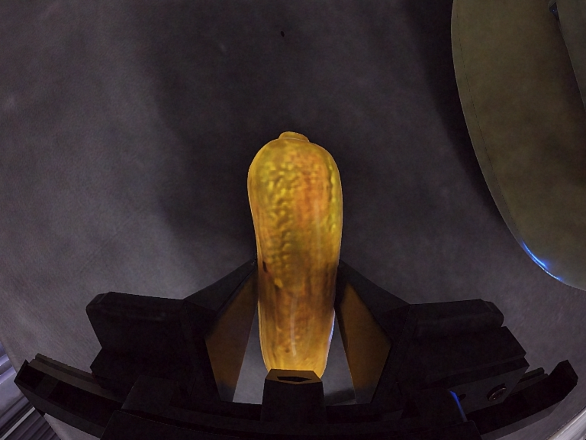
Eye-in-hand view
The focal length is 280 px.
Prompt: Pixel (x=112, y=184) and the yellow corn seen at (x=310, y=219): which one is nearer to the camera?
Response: That's the yellow corn seen at (x=310, y=219).

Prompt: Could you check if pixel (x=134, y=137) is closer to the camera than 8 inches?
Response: yes

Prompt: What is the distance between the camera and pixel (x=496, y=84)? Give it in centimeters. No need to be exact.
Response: Its depth is about 8 centimeters.

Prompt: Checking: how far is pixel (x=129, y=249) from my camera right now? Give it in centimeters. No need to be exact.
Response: Estimated at 15 centimeters.

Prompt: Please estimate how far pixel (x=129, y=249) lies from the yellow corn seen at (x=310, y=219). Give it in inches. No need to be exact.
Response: That's roughly 5 inches.

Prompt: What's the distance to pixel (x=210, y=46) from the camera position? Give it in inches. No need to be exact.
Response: It's about 5 inches away.

